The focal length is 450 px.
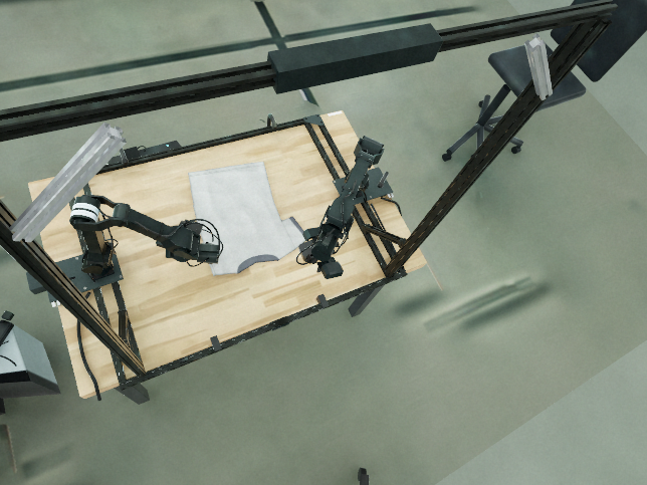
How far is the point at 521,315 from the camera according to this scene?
8.243 feet

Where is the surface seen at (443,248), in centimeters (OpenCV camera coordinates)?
(70.1, 3.5, 261.4)

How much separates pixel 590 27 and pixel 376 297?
1.820m

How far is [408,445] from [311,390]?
516 millimetres

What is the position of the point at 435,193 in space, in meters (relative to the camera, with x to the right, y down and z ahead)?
(0.697, -0.307, 2.783)

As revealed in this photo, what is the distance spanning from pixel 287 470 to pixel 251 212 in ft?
3.798

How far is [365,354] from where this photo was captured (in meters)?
2.250

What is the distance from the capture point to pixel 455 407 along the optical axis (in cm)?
221.7

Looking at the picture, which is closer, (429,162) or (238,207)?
(238,207)

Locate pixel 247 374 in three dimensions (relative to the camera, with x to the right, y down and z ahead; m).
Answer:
(-0.356, 0.618, 2.107)

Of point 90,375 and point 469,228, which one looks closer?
point 90,375

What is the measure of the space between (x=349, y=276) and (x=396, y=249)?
0.731 ft

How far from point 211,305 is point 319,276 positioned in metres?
0.381

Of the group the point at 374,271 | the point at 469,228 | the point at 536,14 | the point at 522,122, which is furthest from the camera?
the point at 469,228

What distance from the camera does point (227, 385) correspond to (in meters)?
2.069

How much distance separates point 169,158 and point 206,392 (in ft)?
3.483

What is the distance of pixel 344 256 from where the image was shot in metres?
1.630

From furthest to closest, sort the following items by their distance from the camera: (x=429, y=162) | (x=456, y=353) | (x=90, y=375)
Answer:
(x=429, y=162) → (x=456, y=353) → (x=90, y=375)

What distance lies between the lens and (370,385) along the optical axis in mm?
2188

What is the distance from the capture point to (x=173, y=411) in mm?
1980

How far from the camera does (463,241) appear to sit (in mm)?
2662

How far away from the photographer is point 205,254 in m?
1.299

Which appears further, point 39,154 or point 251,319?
point 39,154
